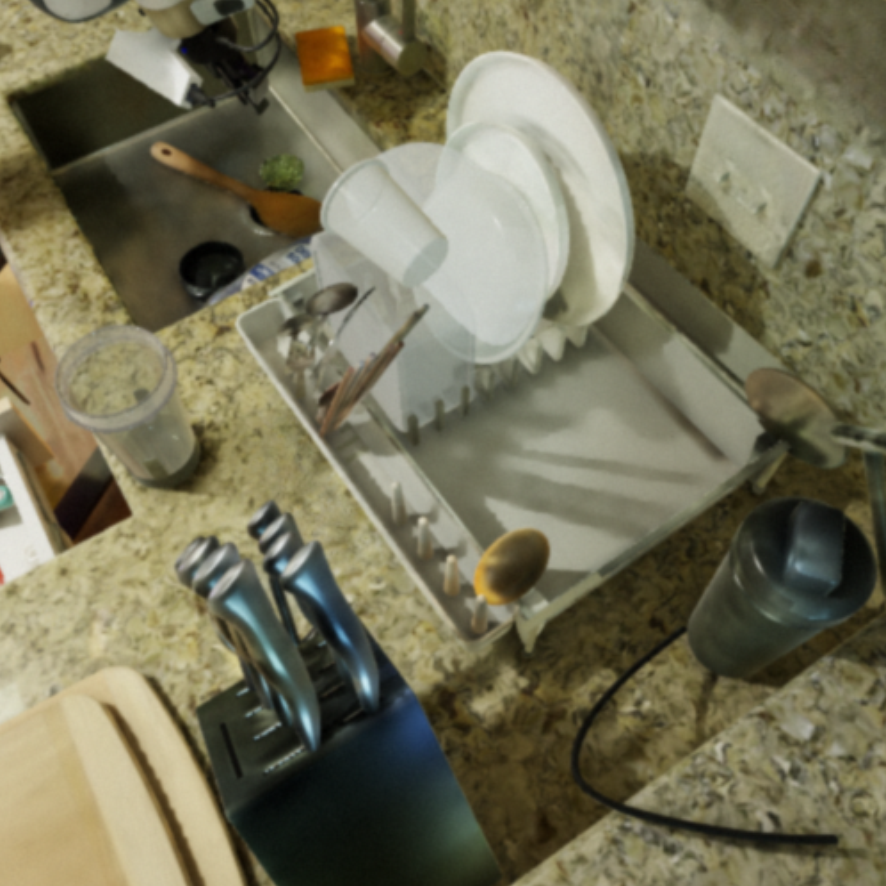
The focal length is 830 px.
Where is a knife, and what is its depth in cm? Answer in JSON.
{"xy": [237, 584], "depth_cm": 44.1}
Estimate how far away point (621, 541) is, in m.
0.77
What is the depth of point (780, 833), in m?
0.53
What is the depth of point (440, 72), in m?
1.13
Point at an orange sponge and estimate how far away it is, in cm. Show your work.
Position in the image: (331, 68)
Opposite edges: (299, 63), (350, 54)
Apparent size = √((350 - 299)² + (63 - 54)²) = 52 px
Real size ≈ 7.2 cm
Depth = focal length · real size / apparent size = 830 · 7.2 / 52 = 114.9 cm
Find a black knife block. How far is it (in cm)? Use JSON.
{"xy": [404, 847], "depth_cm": 54.1}
